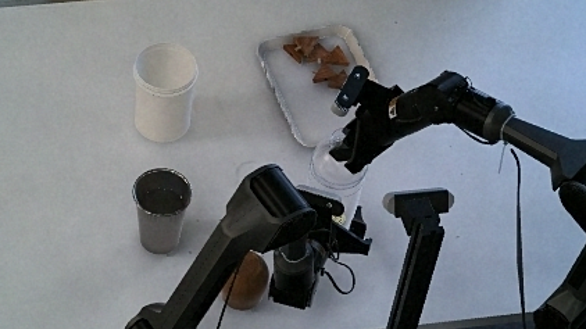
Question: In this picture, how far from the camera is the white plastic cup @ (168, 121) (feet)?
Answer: That's 9.5 ft.

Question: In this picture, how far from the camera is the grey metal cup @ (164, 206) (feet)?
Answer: That's 9.0 ft.

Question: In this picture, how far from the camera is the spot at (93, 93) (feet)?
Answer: That's 9.8 ft.

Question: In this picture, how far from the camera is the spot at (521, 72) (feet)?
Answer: That's 10.1 ft.

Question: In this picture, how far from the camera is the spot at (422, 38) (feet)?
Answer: That's 10.2 ft.

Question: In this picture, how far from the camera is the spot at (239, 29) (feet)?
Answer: That's 10.1 ft.

